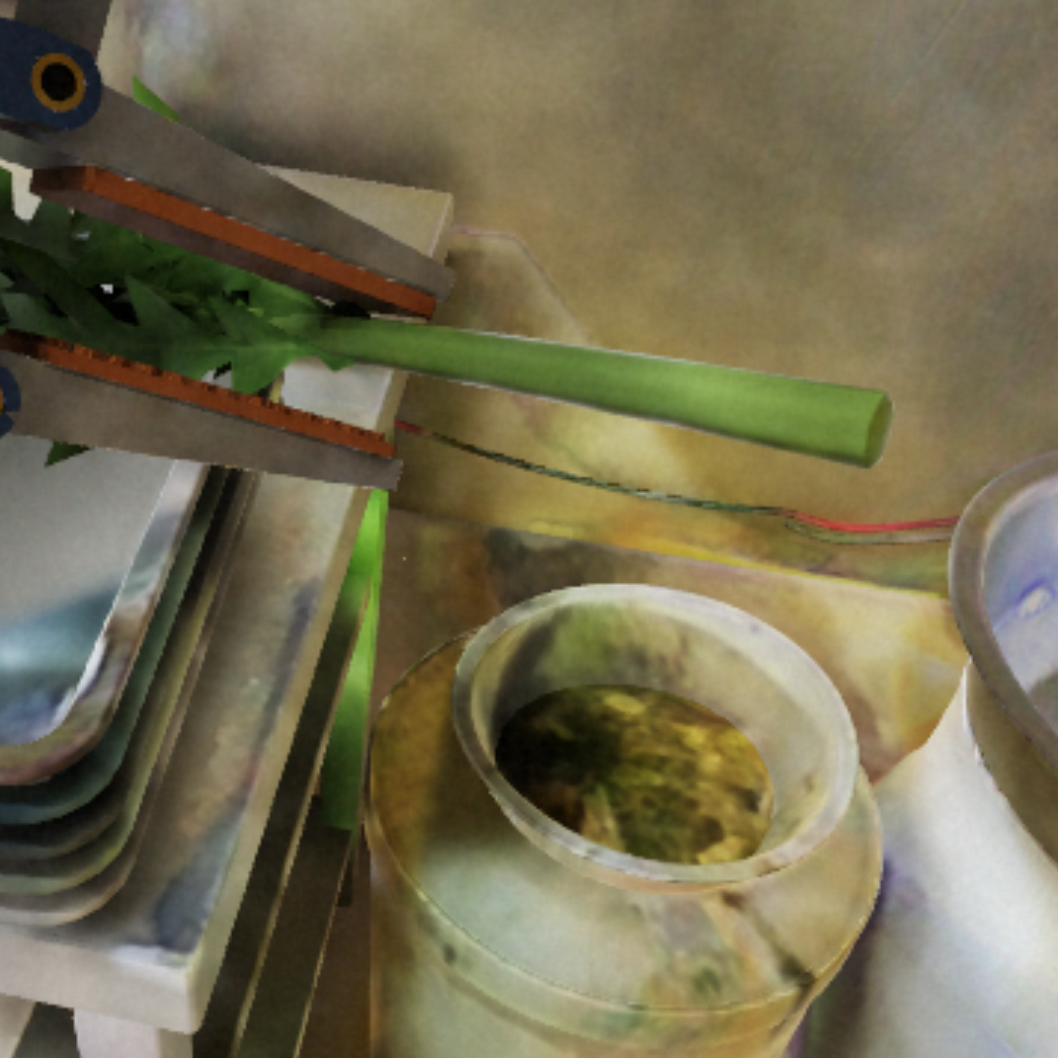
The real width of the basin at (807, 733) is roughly 26.5 cm.
